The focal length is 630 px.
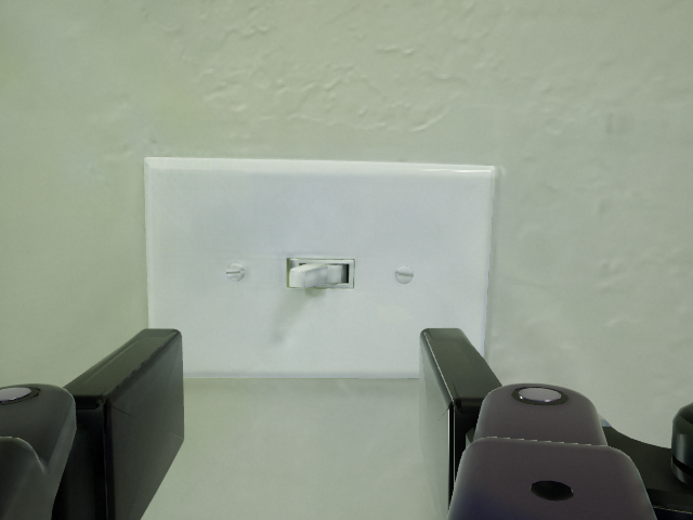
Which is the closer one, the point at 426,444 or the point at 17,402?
the point at 17,402

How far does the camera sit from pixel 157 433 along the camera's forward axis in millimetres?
95

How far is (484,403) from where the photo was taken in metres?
0.067

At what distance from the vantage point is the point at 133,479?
0.084 m

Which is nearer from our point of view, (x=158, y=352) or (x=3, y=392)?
(x=3, y=392)

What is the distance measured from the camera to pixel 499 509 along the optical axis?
0.118ft

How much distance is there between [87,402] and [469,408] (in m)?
0.045

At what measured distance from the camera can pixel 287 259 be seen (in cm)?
22.9

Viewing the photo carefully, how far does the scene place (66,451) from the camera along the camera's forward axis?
0.202ft

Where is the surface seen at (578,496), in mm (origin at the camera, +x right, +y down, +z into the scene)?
(14, 14, 37)

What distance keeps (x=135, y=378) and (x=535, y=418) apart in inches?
2.07

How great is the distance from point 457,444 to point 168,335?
0.177 feet

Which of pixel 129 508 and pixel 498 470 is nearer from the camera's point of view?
pixel 498 470

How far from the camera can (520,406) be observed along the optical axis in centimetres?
6.4

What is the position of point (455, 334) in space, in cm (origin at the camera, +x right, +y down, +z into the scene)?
(1.8, 1.2, 10.6)

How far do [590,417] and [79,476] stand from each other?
0.055 meters

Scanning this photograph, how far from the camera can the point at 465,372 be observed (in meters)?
0.086
